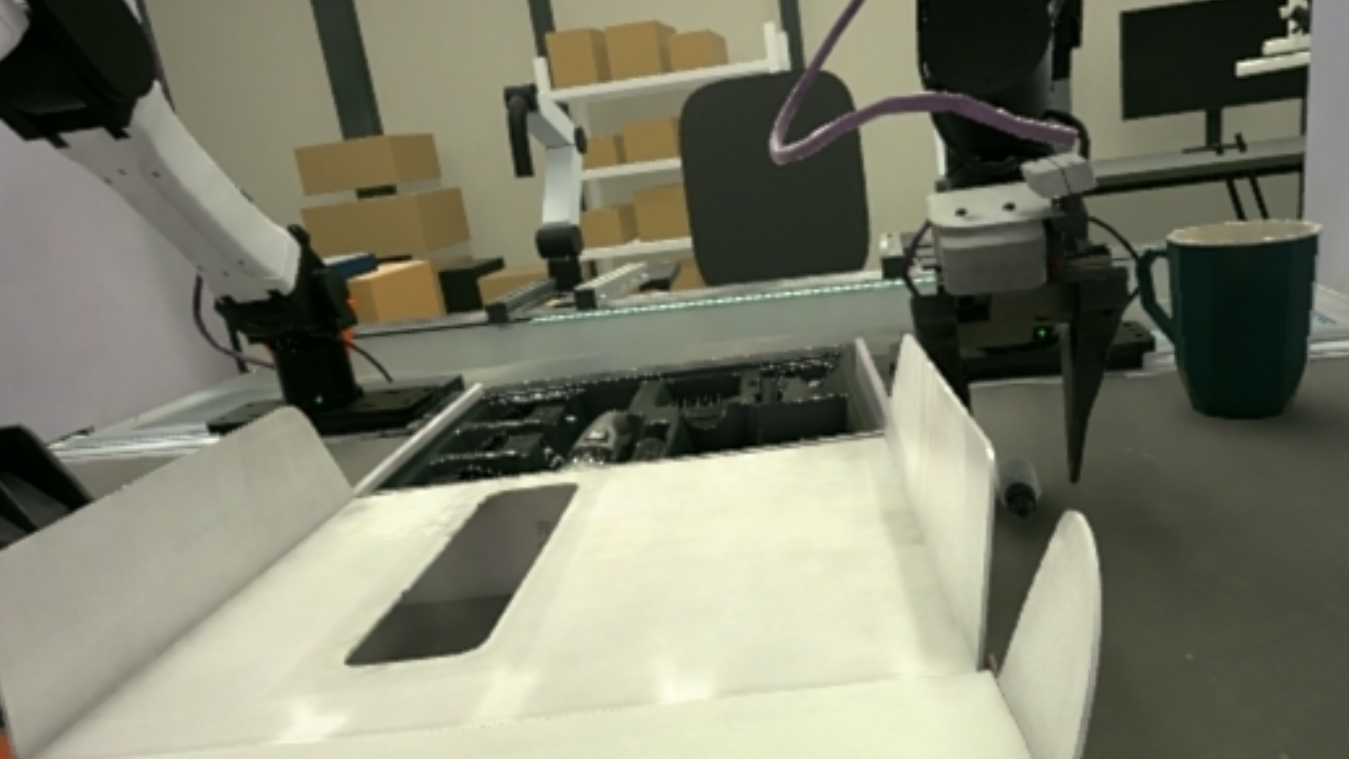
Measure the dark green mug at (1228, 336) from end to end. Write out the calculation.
Physical span ≈ 13.1 cm
Endpoints: (1228, 222), (1228, 419)
Span in the image = 419 − 222 = 197 px
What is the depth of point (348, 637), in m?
0.302
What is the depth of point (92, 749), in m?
0.254
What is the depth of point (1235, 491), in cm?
47.3
